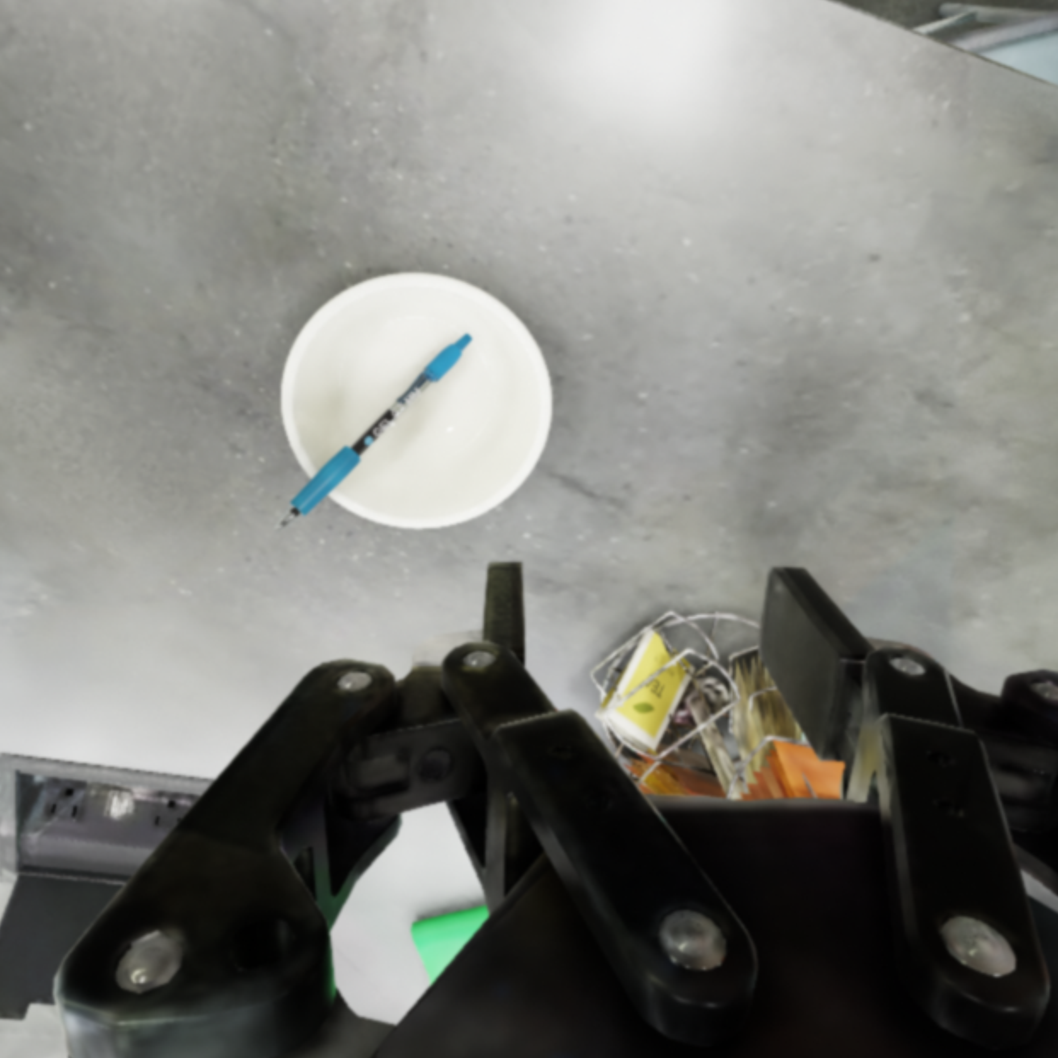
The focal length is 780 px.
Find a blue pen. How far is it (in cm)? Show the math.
Position in the image: (329, 471)
Opposite edges: (275, 531), (471, 335)
Size in the image = √((471 - 275)² + (531 - 335)²) = 277 px
Real size ≈ 14.3 cm
Depth = focal length × real size / size in the image = 780 × 14.3 / 277 = 40.3 cm
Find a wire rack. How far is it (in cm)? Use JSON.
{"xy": [711, 701], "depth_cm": 55.7}
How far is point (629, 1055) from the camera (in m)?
0.066
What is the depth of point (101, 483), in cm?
45.2
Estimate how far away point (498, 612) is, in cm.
14.1
